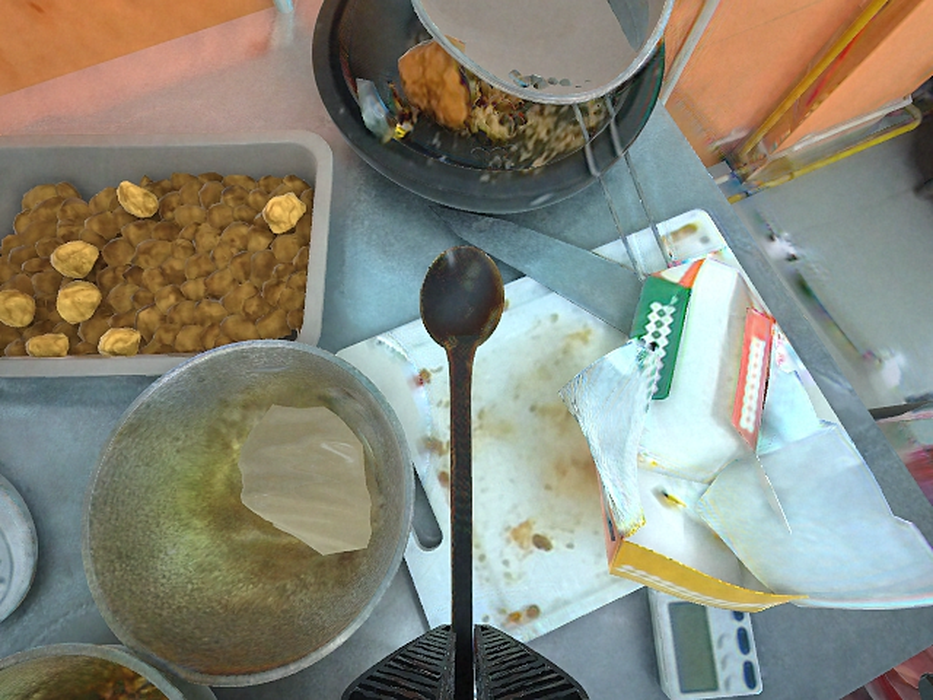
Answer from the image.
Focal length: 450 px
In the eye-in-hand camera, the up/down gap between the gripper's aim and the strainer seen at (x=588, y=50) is 366 millimeters up.
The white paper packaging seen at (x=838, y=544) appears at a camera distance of 240 millimeters.
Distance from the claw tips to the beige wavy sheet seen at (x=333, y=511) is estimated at 148 millimeters.
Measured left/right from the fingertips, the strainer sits 107 millimeters to the right.
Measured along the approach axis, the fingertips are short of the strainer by 227 millimeters.
